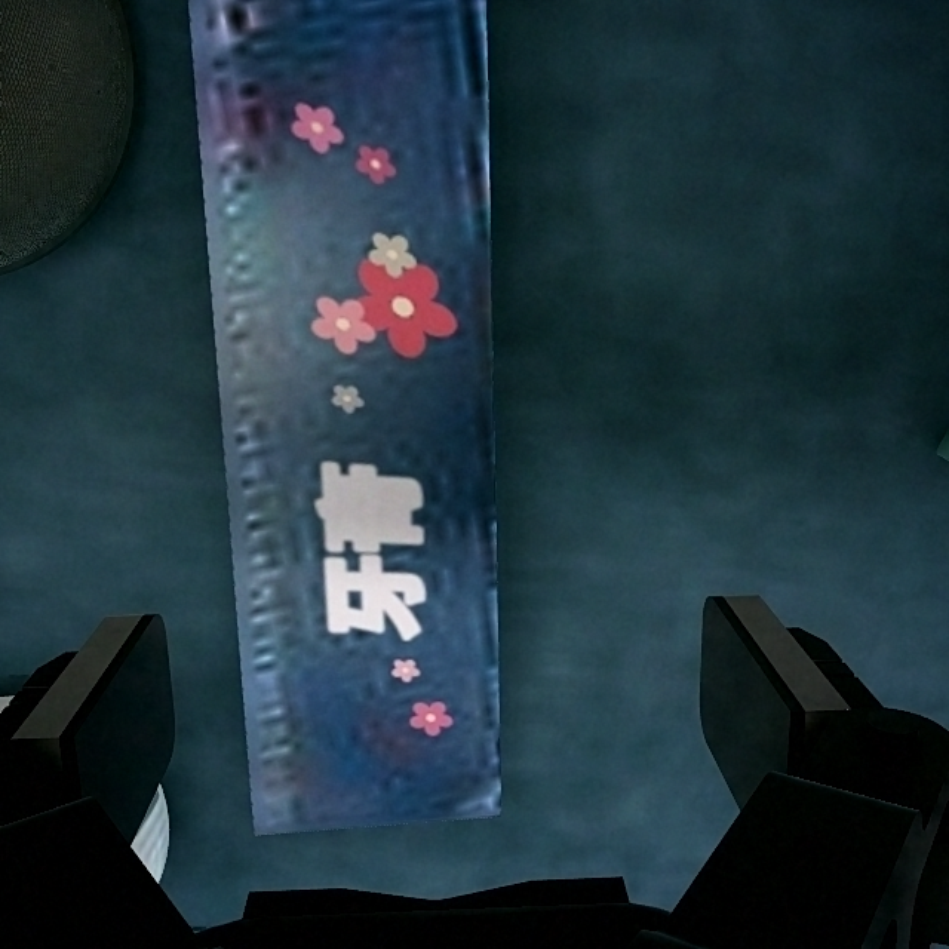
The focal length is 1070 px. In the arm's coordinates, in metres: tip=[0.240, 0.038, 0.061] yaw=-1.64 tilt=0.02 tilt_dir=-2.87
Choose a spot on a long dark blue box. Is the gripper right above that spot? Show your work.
Long dark blue box: at (393, 149)
Spot straight below the gripper: (435, 545)
Offset right in the picture ≈ -0.005 m
Offset up in the picture ≈ 0.072 m
Picture right, in the arm's axes = (cos(yaw), sin(yaw)) = (cos(-1.64), sin(-1.64)) = (-0.069, -0.998)
Picture up, in the arm's axes = (-sin(yaw), cos(yaw)) = (0.998, -0.069)
Move = offset right × picture right + offset up × picture up = -0.005 × (-0.069, -0.998) + 0.072 × (0.998, -0.069) = (0.072, 0.000) m
New position = tip + move = (0.240, 0.038) + (0.072, 0.000) = (0.312, 0.038) m
Length of the move = √(0.072² + 0.000²) = 0.072 m
Lined up (within 0.02 m)? 0.072 ≥ 0.02, so no
